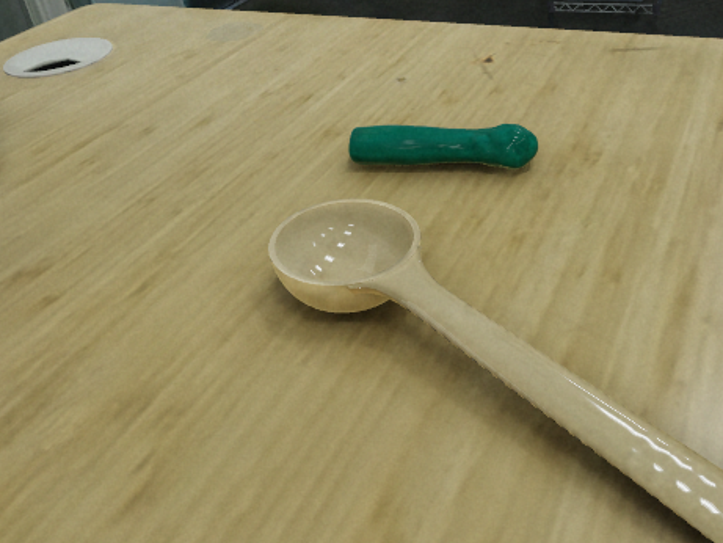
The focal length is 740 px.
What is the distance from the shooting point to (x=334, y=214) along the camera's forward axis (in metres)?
0.34

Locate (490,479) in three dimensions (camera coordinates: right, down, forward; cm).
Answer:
(4.2, 6.8, 24.1)

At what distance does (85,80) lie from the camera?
1.932ft

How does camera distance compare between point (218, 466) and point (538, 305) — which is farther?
point (538, 305)

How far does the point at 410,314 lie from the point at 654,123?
8.63 inches

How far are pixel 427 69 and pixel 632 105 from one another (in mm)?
152

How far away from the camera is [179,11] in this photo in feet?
2.37

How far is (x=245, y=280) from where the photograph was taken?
347 mm

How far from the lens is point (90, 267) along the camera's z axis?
14.54 inches

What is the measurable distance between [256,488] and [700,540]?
0.455 feet

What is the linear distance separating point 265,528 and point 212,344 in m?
0.10

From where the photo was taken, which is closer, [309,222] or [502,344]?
[502,344]

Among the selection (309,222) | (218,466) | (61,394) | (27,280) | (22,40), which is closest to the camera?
(218,466)

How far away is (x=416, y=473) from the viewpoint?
0.25 m

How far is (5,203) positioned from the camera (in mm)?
434

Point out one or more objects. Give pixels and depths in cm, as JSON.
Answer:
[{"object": "teal toy vegetable", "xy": [480, 143], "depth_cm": 39.6}]

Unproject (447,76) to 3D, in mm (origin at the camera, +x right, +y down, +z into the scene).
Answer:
(61, -138, 521)

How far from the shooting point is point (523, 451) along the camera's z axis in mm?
249
